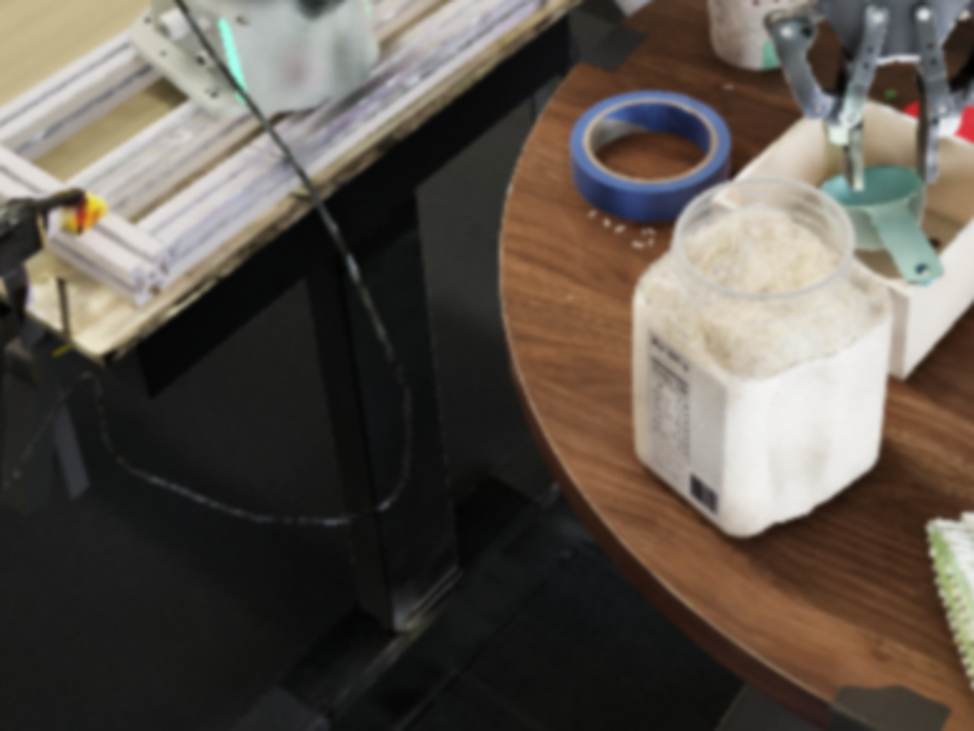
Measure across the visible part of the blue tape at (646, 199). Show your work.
Physical size ≈ 9.7 cm
Edges: (569, 155), (729, 155)
Apparent size = 729 - 569 = 160 px
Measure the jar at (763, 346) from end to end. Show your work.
Physical size ≈ 17.5 cm
Edges: (763, 176), (763, 529)
Apparent size = 529 - 176 = 353 px
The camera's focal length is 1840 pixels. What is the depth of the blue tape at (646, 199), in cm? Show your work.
Depth = focal length · physical size / apparent size = 1840 · 9.7 / 160 = 111.5 cm
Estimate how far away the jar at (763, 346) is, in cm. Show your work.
Depth = focal length · physical size / apparent size = 1840 · 17.5 / 353 = 91.2 cm
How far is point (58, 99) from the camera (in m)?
1.541
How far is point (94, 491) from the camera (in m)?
2.278
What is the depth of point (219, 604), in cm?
214.2
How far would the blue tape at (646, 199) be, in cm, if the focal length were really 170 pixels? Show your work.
Depth = focal length · physical size / apparent size = 170 · 9.7 / 160 = 10.3 cm
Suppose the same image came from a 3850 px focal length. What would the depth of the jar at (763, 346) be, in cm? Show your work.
Depth = focal length · physical size / apparent size = 3850 · 17.5 / 353 = 190.9 cm
